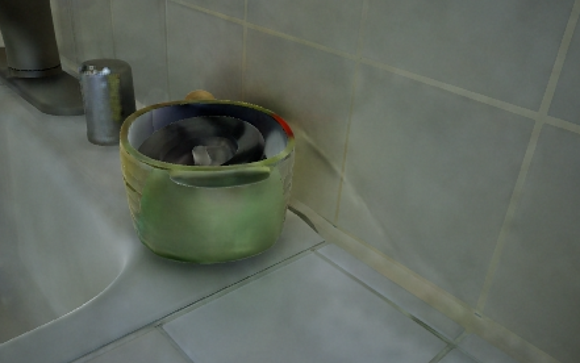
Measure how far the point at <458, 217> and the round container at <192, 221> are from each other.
5.6 inches
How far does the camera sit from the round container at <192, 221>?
10.8 inches
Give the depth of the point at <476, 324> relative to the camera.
10.7 inches
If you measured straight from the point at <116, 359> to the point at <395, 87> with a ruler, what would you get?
7.8 inches
